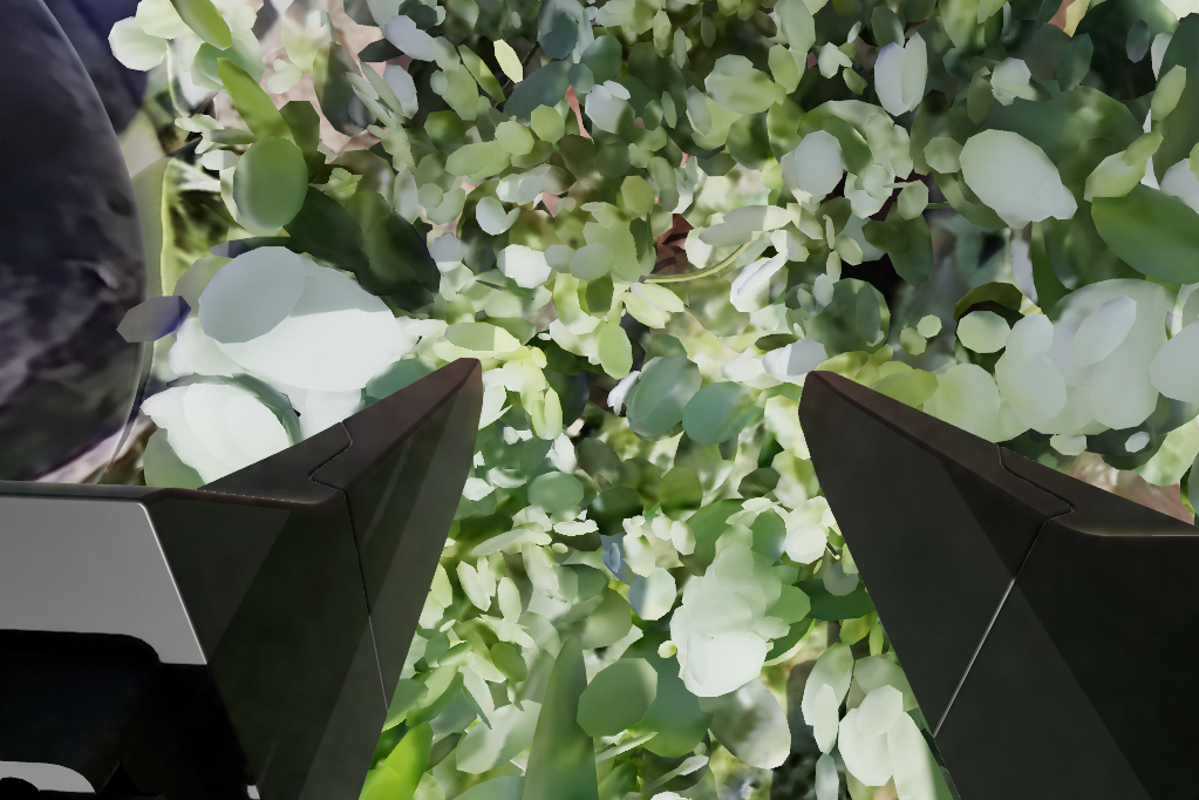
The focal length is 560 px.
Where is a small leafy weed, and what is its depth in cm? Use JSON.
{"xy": [591, 330], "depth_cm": 12.6}
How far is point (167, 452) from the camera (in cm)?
15.5
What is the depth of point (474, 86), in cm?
12.3
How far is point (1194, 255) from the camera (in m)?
0.090
